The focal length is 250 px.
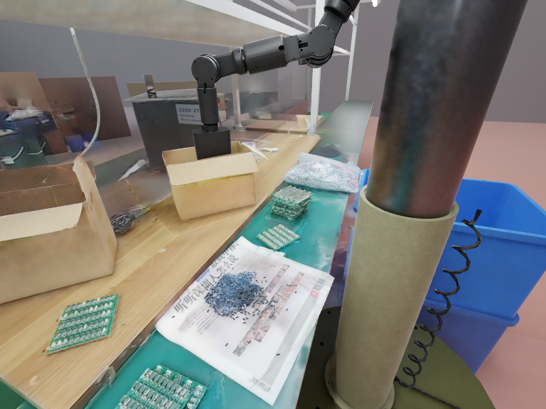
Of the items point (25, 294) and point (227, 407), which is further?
point (25, 294)

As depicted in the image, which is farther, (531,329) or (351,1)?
(531,329)

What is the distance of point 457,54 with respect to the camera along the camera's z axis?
0.943 ft

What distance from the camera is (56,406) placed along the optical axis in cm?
31.8

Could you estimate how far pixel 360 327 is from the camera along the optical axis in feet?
1.750

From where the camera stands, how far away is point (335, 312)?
0.946 meters

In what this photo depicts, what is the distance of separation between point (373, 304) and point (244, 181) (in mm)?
453

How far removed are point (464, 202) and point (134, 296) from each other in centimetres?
129.9

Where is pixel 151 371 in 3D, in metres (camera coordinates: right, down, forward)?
(-0.171, 0.236, 0.356)

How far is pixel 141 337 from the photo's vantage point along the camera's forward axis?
40.5 centimetres

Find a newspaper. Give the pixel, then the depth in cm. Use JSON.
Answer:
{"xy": [249, 368], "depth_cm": 37.6}

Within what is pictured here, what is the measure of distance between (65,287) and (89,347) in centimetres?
17.5

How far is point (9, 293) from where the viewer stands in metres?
0.456

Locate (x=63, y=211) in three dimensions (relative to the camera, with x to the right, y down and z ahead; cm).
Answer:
(-35.3, 1.1, 42.4)

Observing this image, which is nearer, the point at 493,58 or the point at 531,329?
the point at 493,58

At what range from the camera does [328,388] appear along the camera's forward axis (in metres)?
0.710

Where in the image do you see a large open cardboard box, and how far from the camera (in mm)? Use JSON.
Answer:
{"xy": [207, 187], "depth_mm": 697}

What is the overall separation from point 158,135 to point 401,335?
0.999 meters

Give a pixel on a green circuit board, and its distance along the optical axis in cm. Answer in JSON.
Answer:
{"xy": [89, 319], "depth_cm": 42.3}

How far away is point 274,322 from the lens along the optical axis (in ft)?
1.453
